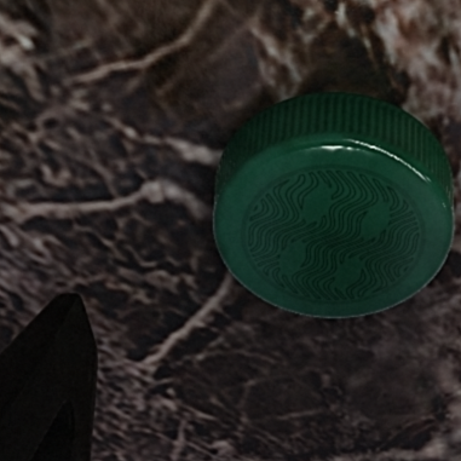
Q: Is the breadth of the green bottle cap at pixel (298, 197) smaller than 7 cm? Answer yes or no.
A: yes
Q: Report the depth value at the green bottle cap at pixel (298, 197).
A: Around 13.2 cm.
